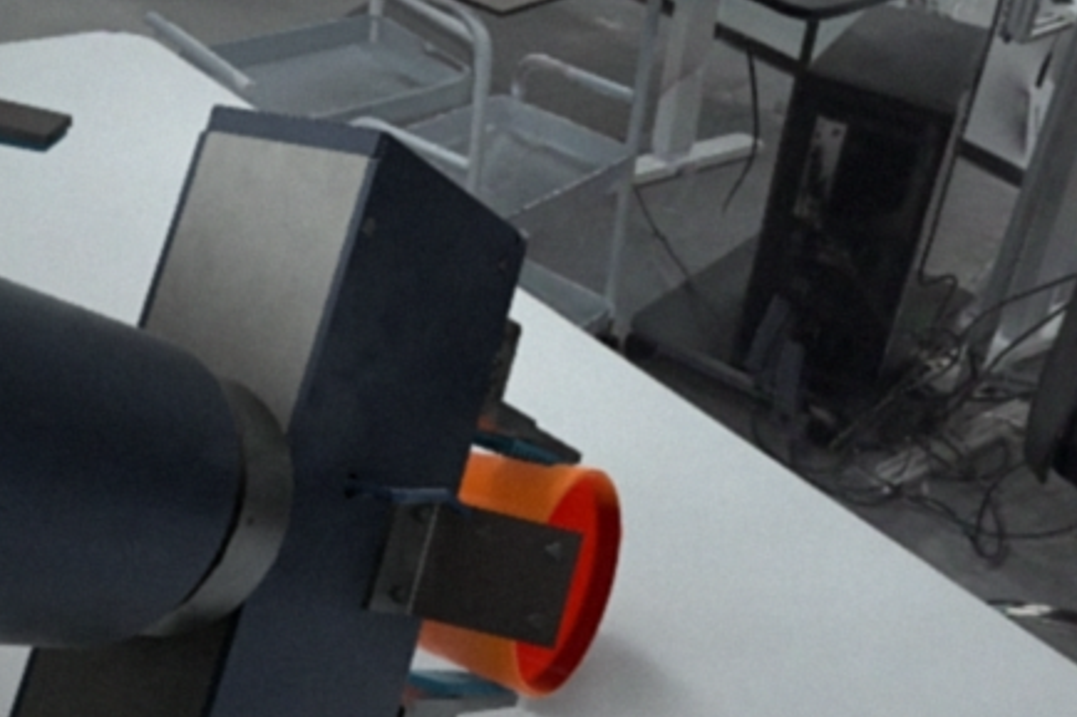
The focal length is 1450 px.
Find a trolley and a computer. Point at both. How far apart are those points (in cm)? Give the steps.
Trolley: pixel (534, 189), depth ≈ 200.9 cm
Computer: pixel (892, 120), depth ≈ 195.9 cm
Gap across the image ≈ 49.9 cm
Depth gap = 200.9 - 195.9 = 5.0 cm
Total distance = sqrt(gap across the image^2 + depth gap^2) = sqrt(49.9^2 + 5.0^2) = 50.1 cm
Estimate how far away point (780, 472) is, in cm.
86.6
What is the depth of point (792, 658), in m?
0.730
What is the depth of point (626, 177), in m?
2.072
